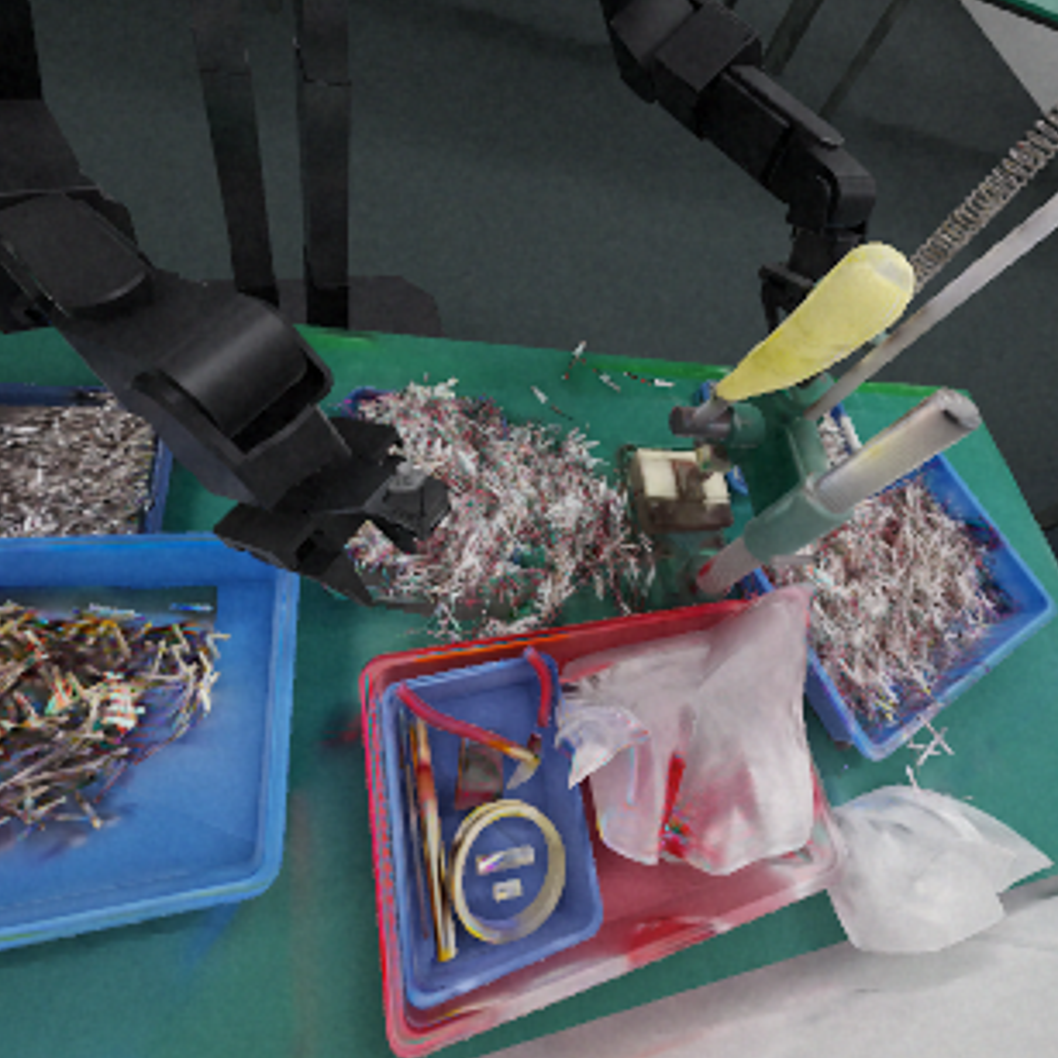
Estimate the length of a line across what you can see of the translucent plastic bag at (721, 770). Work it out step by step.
Real size: about 19.5 cm
Edges: (674, 634), (752, 860)
Apparent size = sqrt((752 - 674)^2 + (860 - 634)^2) = 239 px
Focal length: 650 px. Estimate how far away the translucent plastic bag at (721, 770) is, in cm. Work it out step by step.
Distance from the camera = focal length * real size / apparent size = 650 * 19.5 / 239 = 53.0 cm
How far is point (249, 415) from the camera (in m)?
0.327
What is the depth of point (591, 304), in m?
1.927
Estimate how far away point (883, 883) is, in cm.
55.4
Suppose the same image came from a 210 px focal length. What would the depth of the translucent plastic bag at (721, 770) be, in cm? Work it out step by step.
Distance from the camera = focal length * real size / apparent size = 210 * 19.5 / 239 = 17.1 cm
